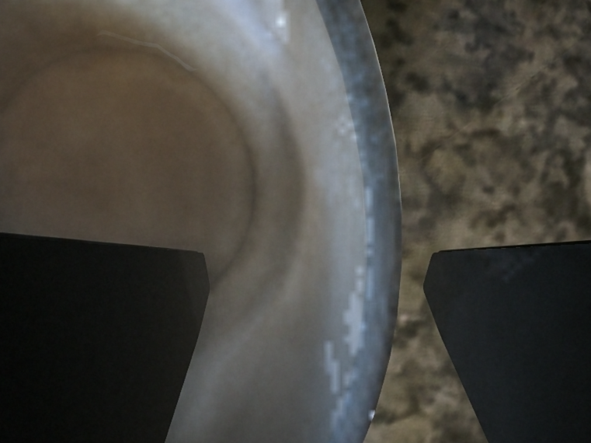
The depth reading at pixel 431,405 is 0.126 m.
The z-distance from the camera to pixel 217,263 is 0.118 m.
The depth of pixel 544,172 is 0.125 m.
